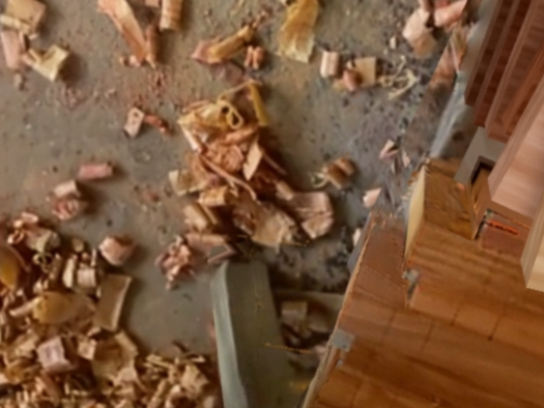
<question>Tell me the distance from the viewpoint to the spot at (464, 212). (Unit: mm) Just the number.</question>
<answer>352</answer>
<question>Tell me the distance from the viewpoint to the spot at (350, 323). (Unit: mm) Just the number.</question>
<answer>352</answer>
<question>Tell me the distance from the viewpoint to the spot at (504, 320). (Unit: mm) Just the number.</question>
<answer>335</answer>
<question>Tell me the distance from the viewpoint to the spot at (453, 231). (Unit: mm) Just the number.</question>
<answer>325</answer>
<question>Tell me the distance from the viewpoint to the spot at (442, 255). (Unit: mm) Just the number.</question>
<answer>328</answer>
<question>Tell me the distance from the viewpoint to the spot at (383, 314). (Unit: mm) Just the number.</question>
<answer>346</answer>
